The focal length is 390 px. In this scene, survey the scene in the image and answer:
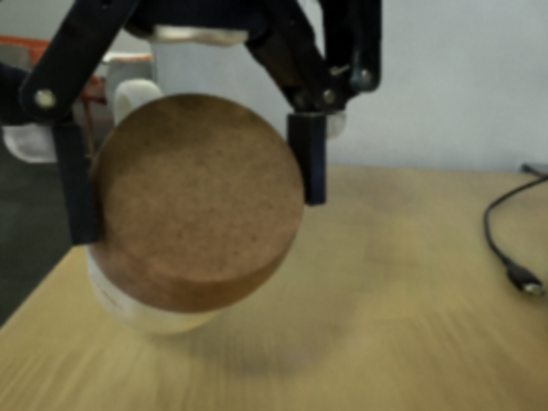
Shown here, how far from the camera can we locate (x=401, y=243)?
371 millimetres

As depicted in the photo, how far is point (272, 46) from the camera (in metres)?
0.144

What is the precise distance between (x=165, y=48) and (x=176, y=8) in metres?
0.489

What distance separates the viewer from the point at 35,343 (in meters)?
0.240

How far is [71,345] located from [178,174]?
15.8 centimetres

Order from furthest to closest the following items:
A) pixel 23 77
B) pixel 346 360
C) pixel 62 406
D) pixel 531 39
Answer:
pixel 531 39, pixel 346 360, pixel 62 406, pixel 23 77

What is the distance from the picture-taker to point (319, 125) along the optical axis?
152 millimetres

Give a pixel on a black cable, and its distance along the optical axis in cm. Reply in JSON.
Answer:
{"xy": [520, 281], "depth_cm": 29.8}

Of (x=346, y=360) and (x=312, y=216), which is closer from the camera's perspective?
(x=346, y=360)

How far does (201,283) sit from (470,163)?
637 mm

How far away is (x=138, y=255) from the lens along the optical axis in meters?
0.127

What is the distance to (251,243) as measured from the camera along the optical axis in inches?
5.57

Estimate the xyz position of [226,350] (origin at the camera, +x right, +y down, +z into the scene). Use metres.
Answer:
(-0.027, 0.086, 0.238)

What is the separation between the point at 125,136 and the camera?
0.140m

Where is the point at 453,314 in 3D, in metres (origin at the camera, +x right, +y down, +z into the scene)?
(0.130, 0.078, 0.274)

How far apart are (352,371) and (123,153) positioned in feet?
0.565

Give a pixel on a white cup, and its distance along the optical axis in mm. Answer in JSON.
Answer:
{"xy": [172, 228], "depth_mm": 134}

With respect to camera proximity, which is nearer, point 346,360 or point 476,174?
point 346,360

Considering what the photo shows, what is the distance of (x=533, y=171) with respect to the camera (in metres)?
0.607
